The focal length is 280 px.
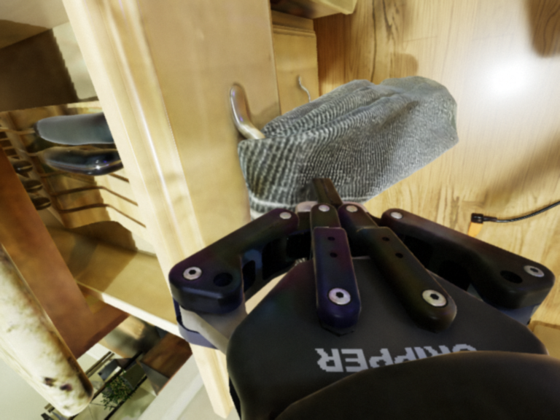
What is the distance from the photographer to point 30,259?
10.35 inches

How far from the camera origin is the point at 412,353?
68 millimetres

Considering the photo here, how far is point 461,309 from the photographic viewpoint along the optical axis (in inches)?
3.16

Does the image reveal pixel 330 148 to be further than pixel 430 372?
Yes

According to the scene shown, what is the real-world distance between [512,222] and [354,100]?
883mm

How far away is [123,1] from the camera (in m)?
0.106

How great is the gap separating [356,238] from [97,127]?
7.49 inches

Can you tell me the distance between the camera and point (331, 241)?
0.096m

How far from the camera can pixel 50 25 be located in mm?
264

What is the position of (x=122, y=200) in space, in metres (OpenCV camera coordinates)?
(-0.159, -0.009, 0.284)

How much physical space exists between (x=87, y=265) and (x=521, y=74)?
99.8cm

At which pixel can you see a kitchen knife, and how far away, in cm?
[76, 159], 21.8 cm

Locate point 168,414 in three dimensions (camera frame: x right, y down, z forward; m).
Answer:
(-0.553, 1.010, 1.384)

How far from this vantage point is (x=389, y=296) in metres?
0.084

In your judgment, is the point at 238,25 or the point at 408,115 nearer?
the point at 238,25

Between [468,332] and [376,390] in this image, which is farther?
[468,332]

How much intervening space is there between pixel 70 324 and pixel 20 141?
20.5 cm

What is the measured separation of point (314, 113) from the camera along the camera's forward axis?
7.97 inches
